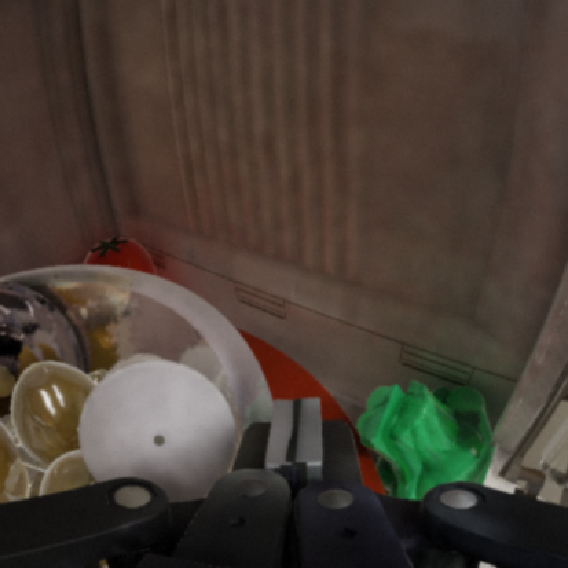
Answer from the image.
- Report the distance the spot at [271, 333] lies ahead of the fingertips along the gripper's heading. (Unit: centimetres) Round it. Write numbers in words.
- thirteen centimetres
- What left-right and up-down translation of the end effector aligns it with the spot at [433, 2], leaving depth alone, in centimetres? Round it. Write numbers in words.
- four centimetres right, thirteen centimetres up
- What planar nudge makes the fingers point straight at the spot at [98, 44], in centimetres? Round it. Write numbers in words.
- thirteen centimetres left, seventeen centimetres up
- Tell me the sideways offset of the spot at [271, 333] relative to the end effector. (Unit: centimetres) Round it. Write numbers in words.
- two centimetres left
